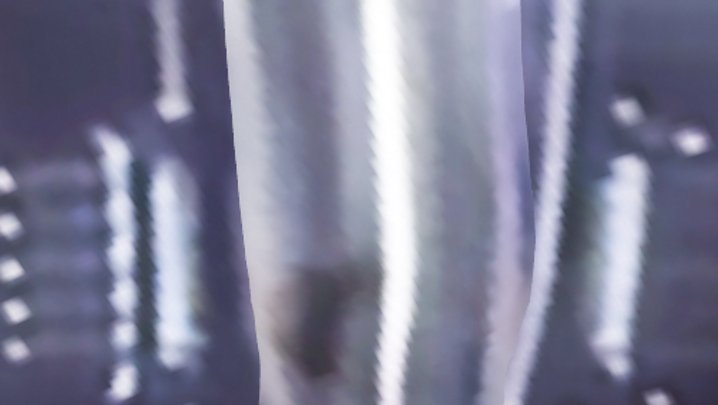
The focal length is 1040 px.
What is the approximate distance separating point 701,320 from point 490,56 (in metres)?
0.022

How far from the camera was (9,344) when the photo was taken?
68 mm

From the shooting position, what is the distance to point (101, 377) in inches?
2.71

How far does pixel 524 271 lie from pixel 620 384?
1.0cm

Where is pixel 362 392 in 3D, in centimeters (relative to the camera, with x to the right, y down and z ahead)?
(0.0, 1.3, 6.9)

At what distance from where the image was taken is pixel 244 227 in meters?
0.066

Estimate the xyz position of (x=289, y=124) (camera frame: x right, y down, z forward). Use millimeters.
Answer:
(-4, -5, 63)

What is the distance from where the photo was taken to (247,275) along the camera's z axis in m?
0.067

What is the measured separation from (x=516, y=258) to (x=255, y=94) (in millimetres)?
19

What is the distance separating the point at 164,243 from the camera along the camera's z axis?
0.217ft

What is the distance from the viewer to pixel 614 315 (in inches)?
2.64

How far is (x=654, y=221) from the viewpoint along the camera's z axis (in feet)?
0.213

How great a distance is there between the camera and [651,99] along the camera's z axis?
63 millimetres

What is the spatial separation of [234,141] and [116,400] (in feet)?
0.064

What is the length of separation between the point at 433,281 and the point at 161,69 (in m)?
0.021

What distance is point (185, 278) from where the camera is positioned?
67mm

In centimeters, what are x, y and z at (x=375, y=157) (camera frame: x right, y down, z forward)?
(0.1, -0.3, 6.3)
